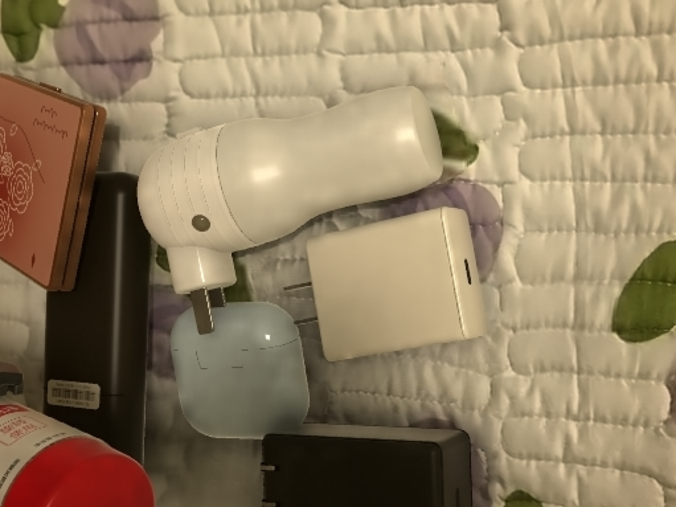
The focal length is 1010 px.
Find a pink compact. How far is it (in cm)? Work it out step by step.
Pixel: (57, 164)
Edge pixels: (18, 271), (53, 86)
Apparent size = √((53 - 18)² + (271 - 86)²) = 188 px
Real size ≈ 7.1 cm
Distance = focal length · real size / apparent size = 1010 · 7.1 / 188 = 38.1 cm
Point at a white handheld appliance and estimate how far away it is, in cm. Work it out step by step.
Pixel: (187, 209)
Edge pixels: (166, 251), (411, 86)
Apparent size = √((411 - 166)² + (251 - 86)²) = 295 px
Real size ≈ 10.2 cm
Distance = focal length · real size / apparent size = 1010 · 10.2 / 295 = 34.9 cm
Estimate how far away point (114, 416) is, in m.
0.37
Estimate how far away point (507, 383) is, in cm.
34.0
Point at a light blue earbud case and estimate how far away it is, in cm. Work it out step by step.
Pixel: (254, 384)
Edge pixels: (229, 303), (249, 438)
Apparent size = √((249 - 229)² + (438 - 303)²) = 136 px
Real size ≈ 5.0 cm
Distance = focal length · real size / apparent size = 1010 · 5.0 / 136 = 37.1 cm
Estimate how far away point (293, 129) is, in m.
0.34
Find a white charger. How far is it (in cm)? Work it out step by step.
Pixel: (376, 269)
Edge pixels: (314, 298), (477, 269)
Apparent size = √((477 - 314)² + (298 - 269)²) = 166 px
Real size ≈ 5.6 cm
Distance = focal length · real size / apparent size = 1010 · 5.6 / 166 = 34.1 cm
